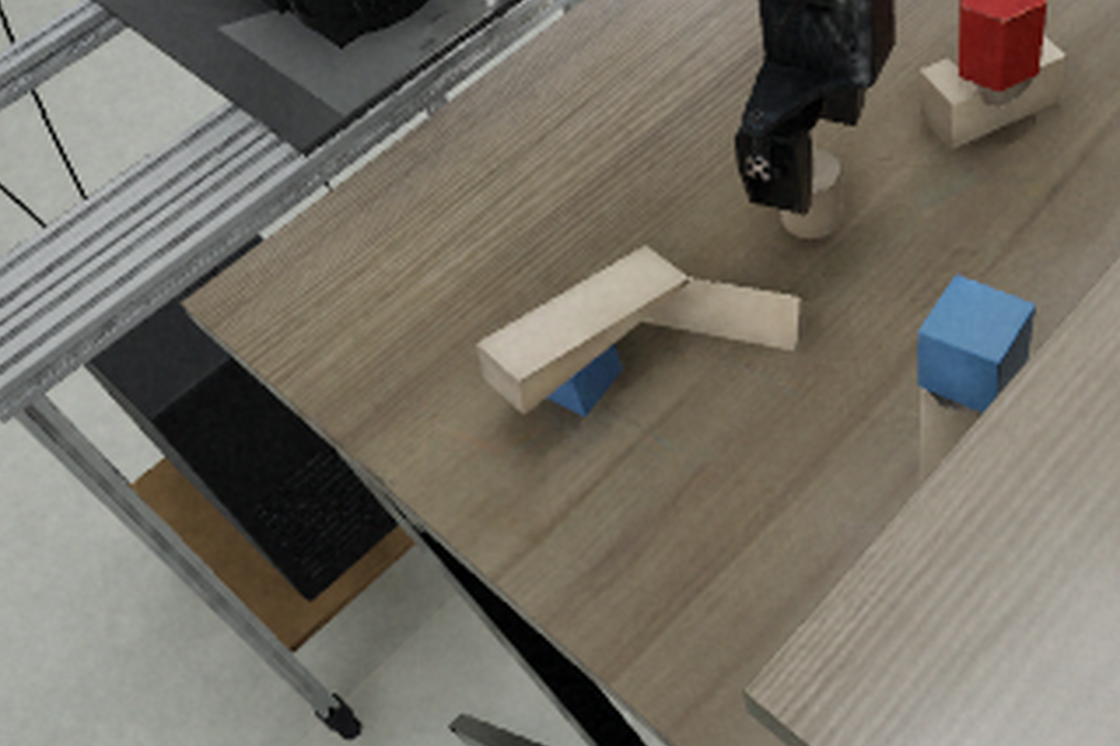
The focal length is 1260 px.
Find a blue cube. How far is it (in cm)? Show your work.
Location: (957, 344)
Edge pixels: (950, 398), (995, 291)
Size in pixels = √((995 - 950)² + (398 - 291)²) = 116 px
Real size ≈ 3.8 cm
Distance = focal length × real size / size in pixels = 1260 × 3.8 / 116 = 41.3 cm
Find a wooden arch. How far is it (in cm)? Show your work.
Location: (943, 96)
Edge pixels: (920, 110), (1063, 75)
Size in pixels = √((1063 - 920)² + (110 - 75)²) = 147 px
Real size ≈ 6.9 cm
Distance = focal length × real size / size in pixels = 1260 × 6.9 / 147 = 59.1 cm
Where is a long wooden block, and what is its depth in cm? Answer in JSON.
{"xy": [523, 351], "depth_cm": 51.3}
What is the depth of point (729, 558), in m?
0.501
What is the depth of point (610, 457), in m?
0.536
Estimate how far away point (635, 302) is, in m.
0.533
